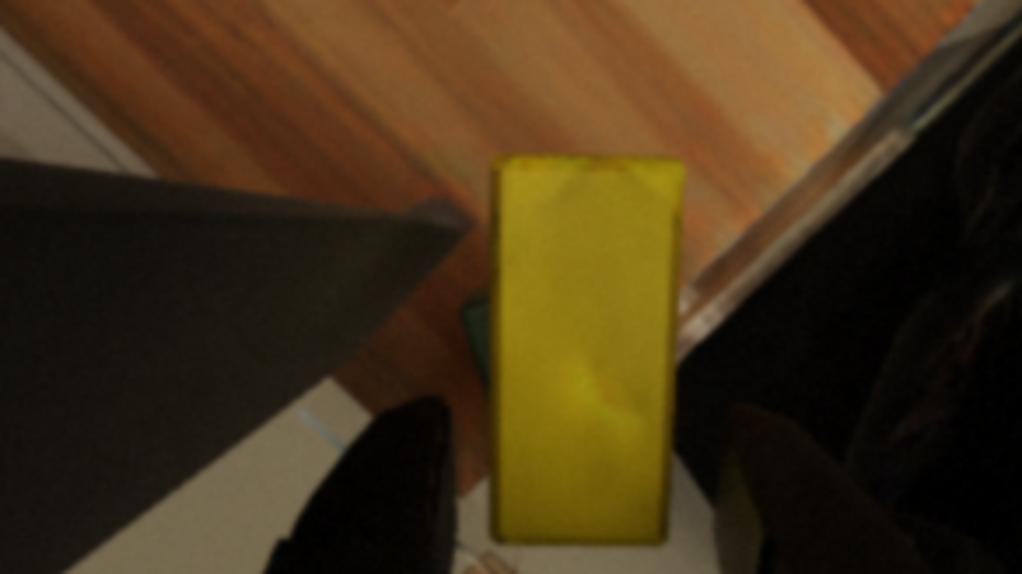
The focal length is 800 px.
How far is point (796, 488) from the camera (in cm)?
10.6
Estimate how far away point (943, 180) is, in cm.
50.1
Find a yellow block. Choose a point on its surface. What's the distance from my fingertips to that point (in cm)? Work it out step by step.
Where the fingertips would meet: pixel (585, 456), depth ≈ 13.1 cm
Yellow block: pixel (607, 288), depth ≈ 11.6 cm
Ahead = object depth − fingertip depth = 11.6 − 13.1 = -1.5 cm
Right of the fingertips ≈ 0.2 cm
Down from the fingertips ≈ -2.6 cm
Distance = √(ahead² + right² + down²) = √((-1.5)² + 0.2² + (-2.6)²) = 3.0 cm
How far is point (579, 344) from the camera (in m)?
0.12
